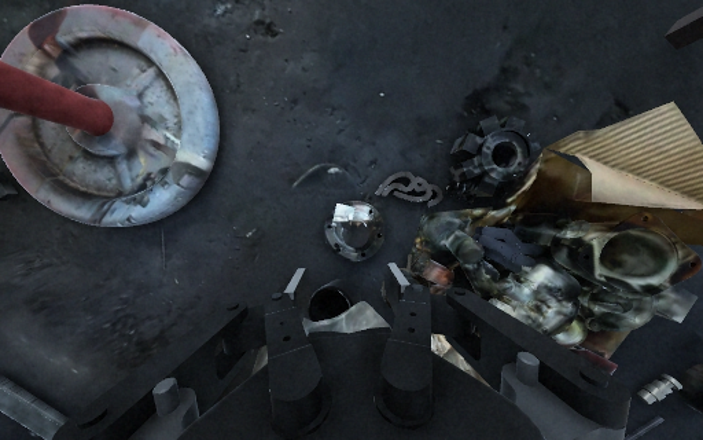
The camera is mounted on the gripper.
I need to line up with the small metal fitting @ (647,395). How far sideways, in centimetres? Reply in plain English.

I need to move sideways to line up with the small metal fitting @ (647,395), and the move is 36.7 centimetres to the right.

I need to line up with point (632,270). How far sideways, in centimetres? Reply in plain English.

I need to move sideways to line up with point (632,270), and the move is 25.3 centimetres to the right.

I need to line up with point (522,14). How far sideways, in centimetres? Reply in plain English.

I need to move sideways to line up with point (522,14), and the move is 19.6 centimetres to the right.

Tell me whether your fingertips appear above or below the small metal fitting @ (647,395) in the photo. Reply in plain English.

The fingertips appear above the small metal fitting @ (647,395) in the photo.

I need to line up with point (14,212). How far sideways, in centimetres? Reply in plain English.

I need to move sideways to line up with point (14,212), and the move is 37.4 centimetres to the left.

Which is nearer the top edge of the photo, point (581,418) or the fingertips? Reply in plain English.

The fingertips are closer to the top edge than point (581,418).

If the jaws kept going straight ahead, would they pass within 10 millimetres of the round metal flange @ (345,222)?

No

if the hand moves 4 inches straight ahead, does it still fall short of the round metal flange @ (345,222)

No

